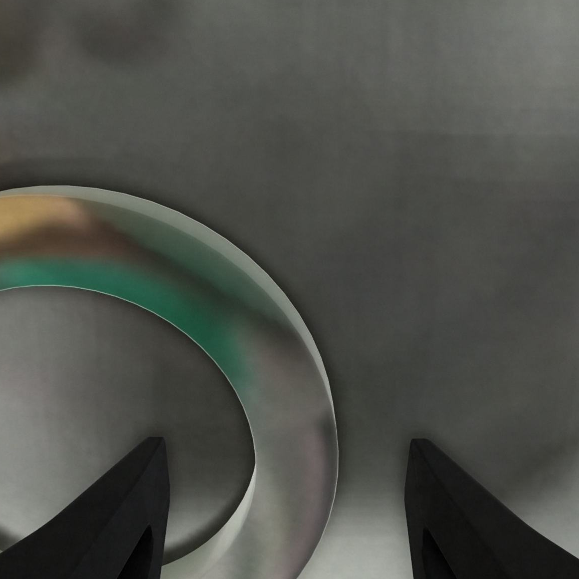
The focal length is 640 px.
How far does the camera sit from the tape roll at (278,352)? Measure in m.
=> 0.103 m
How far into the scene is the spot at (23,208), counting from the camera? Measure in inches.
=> 3.8 in
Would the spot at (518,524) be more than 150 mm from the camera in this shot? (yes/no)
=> no
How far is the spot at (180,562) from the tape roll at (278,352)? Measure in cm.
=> 5.3 cm
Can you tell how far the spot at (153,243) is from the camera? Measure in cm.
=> 9.7 cm
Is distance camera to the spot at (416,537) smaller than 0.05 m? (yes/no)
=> no
